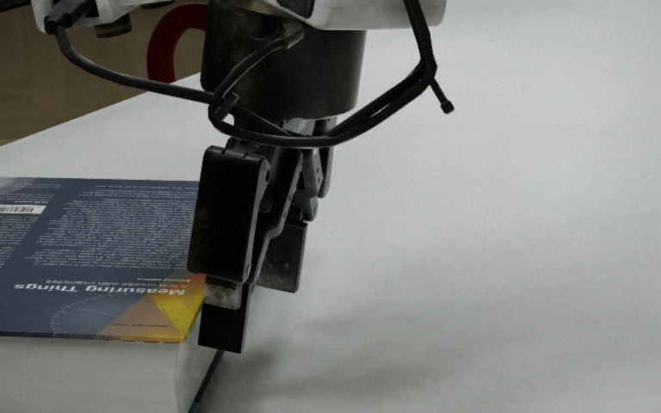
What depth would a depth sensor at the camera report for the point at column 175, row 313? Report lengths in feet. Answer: about 4 ft
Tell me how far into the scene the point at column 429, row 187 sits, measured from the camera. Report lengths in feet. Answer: about 5 ft
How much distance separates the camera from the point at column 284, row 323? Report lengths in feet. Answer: about 4 ft
